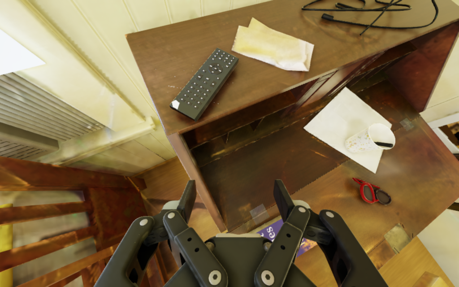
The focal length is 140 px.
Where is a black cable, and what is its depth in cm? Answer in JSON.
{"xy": [330, 17], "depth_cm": 37.9}
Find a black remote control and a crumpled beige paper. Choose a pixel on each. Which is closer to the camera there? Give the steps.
Black remote control: pixel (197, 97), depth ~ 25.2 cm
Crumpled beige paper: pixel (268, 43), depth ~ 33.5 cm
Comparison: 25.2 < 33.5
Closer: black remote control
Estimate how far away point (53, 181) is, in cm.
50.9
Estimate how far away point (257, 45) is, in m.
0.331
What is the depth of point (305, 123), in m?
0.572
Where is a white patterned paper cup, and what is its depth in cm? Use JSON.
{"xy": [365, 139], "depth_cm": 46.8}
